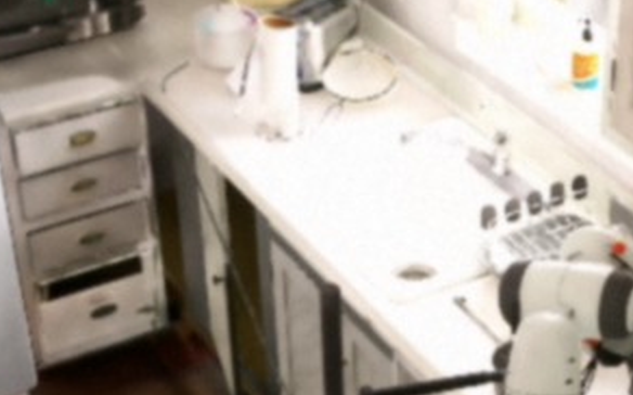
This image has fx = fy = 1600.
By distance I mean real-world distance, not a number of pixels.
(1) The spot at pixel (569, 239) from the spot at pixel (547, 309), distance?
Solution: Roughly 0.15 m.
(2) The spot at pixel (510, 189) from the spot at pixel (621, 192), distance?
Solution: Roughly 0.29 m.
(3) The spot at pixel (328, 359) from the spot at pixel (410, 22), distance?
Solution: Roughly 2.08 m.
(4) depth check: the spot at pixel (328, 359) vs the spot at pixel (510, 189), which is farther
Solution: The spot at pixel (510, 189).
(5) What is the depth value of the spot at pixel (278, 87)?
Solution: Roughly 3.91 m.
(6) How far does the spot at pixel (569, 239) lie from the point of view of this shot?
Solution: Roughly 2.42 m.
